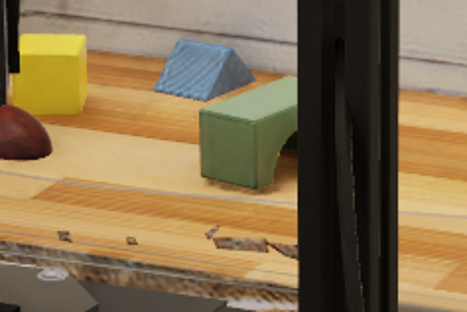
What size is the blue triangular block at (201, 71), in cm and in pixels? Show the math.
Physical size ≈ 4.0 cm
Opposite edges: (165, 64), (253, 82)
Apparent size = √((253 - 165)² + (82 - 64)²) = 90 px
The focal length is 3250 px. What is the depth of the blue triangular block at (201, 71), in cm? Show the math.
Depth = focal length × physical size / apparent size = 3250 × 4.0 / 90 = 144.4 cm
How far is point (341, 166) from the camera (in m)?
0.80
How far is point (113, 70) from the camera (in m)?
1.48
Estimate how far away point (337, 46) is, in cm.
80.9
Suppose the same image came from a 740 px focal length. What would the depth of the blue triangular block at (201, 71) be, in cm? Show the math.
Depth = focal length × physical size / apparent size = 740 × 4.0 / 90 = 32.9 cm
